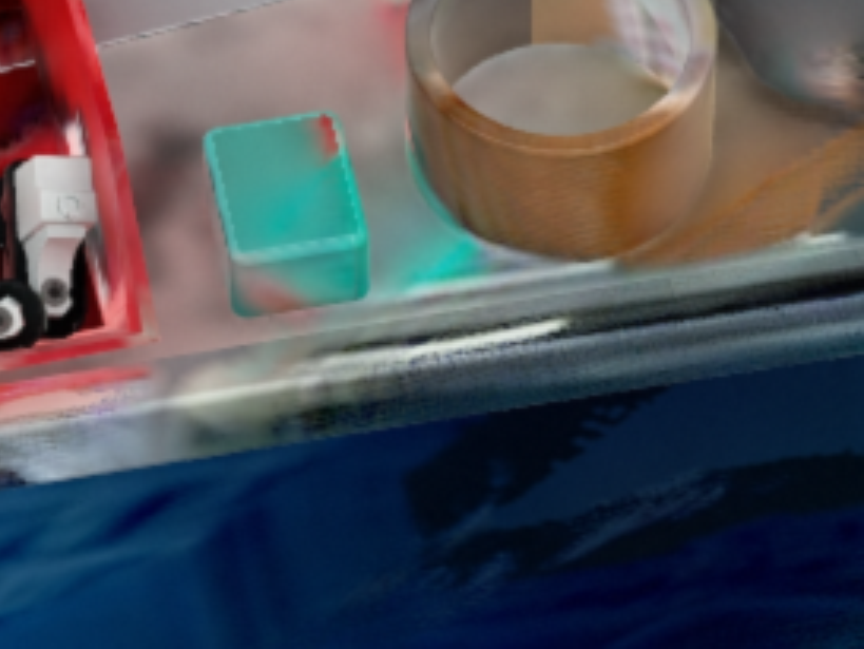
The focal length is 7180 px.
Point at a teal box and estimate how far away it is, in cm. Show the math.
Location: (261, 239)
Edges: (271, 120), (302, 309)
Span in pixels = √((302 − 271)² + (309 − 120)²) = 192 px
True span ≈ 5.7 cm
Distance = focal length × true span ÷ span in pixels = 7180 × 5.7 ÷ 192 = 213.2 cm
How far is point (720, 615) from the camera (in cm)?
238.3
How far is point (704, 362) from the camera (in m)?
2.12
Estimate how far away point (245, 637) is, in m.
2.40
